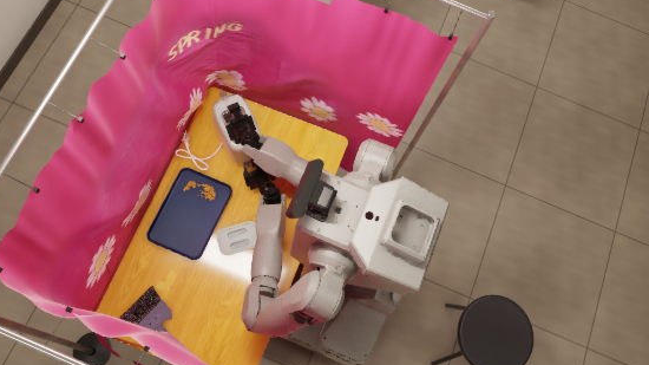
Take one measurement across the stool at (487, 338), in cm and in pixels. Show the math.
Real span ≈ 31.6 cm
Edge pixels: (456, 331), (532, 349)
Apparent span = √((532 − 456)² + (349 − 331)²) = 78 px
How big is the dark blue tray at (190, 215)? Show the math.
Real span ≈ 30.4 cm
Edge pixels: (171, 251), (207, 176)
Apparent span = √((207 − 171)² + (251 − 176)²) = 83 px
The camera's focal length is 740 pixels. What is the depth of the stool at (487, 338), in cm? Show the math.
Depth = focal length × real span / apparent span = 740 × 31.6 / 78 = 299.8 cm
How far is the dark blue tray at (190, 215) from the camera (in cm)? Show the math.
Depth = focal length × real span / apparent span = 740 × 30.4 / 83 = 271.0 cm
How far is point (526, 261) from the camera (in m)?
3.647
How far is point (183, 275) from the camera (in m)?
2.688
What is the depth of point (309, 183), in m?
2.011
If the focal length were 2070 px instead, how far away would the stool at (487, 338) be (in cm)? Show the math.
Depth = focal length × real span / apparent span = 2070 × 31.6 / 78 = 838.6 cm
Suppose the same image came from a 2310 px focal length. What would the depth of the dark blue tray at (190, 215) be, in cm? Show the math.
Depth = focal length × real span / apparent span = 2310 × 30.4 / 83 = 846.1 cm
